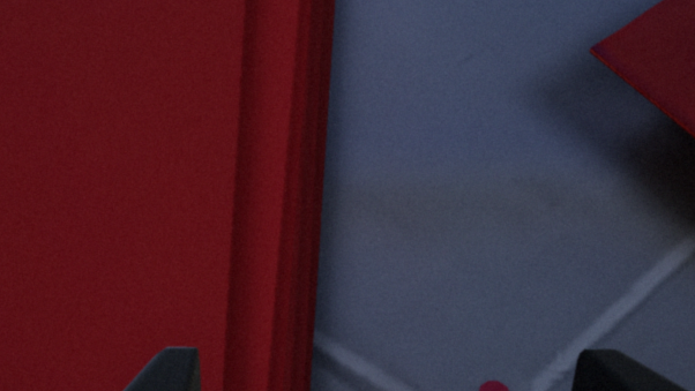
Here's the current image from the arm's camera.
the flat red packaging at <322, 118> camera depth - 0.209 metres.
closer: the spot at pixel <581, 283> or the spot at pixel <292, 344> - The spot at pixel <292, 344>.
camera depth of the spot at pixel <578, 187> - 0.213 metres.
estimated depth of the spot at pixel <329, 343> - 0.188 metres.
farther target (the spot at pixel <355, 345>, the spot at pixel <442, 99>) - The spot at pixel <442, 99>.
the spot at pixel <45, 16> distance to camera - 0.191 metres.
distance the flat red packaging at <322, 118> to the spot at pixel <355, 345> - 0.048 metres.
